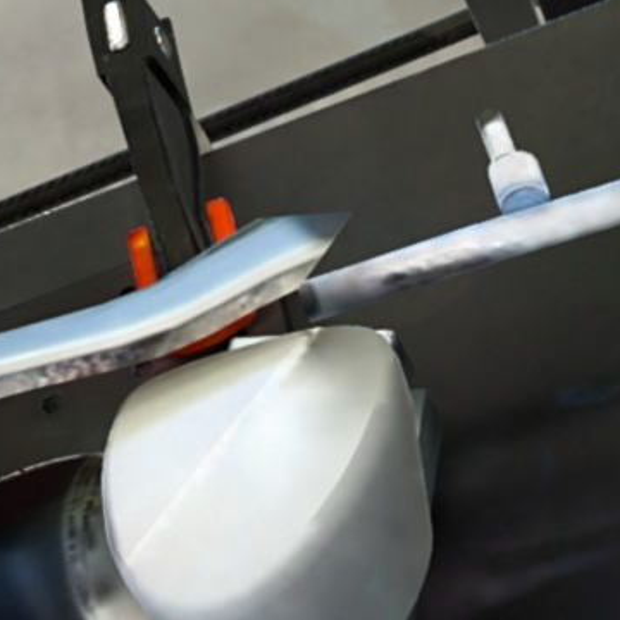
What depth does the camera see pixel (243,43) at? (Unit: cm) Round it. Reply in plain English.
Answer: Close to 168 cm.
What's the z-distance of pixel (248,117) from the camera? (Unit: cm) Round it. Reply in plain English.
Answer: Roughly 121 cm.
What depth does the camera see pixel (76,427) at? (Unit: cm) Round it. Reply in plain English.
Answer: About 57 cm from the camera.
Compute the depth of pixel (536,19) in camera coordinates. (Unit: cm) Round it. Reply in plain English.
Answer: That's 116 cm.
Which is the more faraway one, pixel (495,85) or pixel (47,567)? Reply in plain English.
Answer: It would be pixel (495,85).
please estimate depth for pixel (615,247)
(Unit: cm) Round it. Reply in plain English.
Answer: The depth is 56 cm.
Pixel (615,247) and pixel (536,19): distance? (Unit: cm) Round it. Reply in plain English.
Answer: Just about 62 cm.
